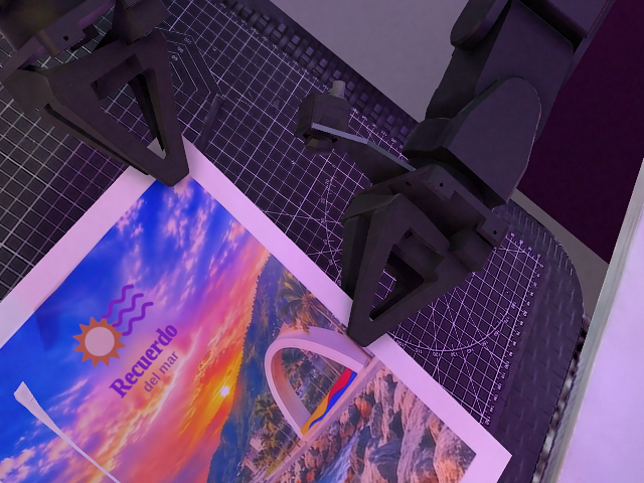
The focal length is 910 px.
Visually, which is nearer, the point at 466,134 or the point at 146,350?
the point at 146,350

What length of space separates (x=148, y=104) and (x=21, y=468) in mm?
202

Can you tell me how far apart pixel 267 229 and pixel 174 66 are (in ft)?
0.63

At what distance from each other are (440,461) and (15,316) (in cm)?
26.4

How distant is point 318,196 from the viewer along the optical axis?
0.68 m

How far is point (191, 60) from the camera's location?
66.2 centimetres

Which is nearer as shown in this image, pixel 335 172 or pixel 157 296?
pixel 157 296

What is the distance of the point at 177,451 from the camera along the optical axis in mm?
485

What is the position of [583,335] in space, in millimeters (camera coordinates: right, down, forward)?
(362, 130, 1264)

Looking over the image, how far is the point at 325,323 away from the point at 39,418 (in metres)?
0.17

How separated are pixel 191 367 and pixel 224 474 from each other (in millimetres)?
61

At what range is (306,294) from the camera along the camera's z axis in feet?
1.74

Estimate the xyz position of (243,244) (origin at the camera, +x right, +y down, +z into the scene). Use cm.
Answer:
(-4.5, 0.1, 51.5)

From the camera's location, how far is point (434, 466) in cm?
55.2

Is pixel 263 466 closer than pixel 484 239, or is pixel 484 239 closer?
pixel 263 466

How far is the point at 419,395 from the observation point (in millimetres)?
554

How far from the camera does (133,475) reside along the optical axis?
47.5 centimetres

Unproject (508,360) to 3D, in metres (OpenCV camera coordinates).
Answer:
(0.146, 0.093, 0.715)

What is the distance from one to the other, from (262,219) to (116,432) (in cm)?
14.2

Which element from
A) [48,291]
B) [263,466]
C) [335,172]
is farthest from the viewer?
[335,172]

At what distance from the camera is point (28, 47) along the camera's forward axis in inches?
17.21

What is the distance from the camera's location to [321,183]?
682mm

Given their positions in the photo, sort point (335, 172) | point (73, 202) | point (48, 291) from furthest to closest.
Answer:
point (335, 172), point (73, 202), point (48, 291)
